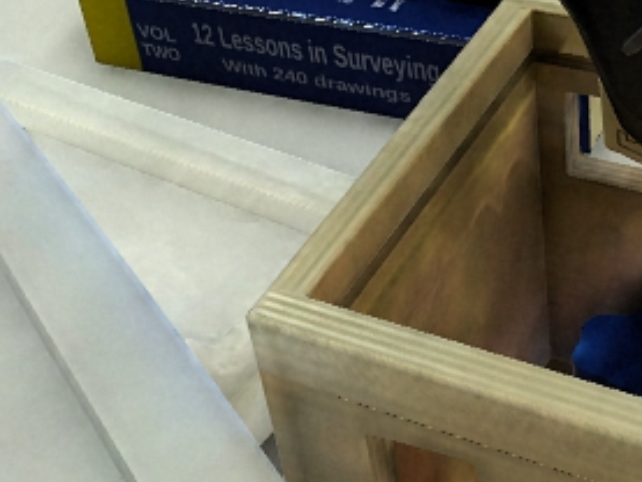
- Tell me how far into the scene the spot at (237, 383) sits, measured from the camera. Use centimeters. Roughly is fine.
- 44 cm
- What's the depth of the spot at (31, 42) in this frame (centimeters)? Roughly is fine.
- 67 cm
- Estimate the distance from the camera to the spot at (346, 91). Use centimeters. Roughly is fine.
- 58 cm
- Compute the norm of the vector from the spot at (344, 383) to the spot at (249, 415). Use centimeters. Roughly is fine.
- 16 cm
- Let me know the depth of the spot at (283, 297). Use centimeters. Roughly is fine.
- 30 cm
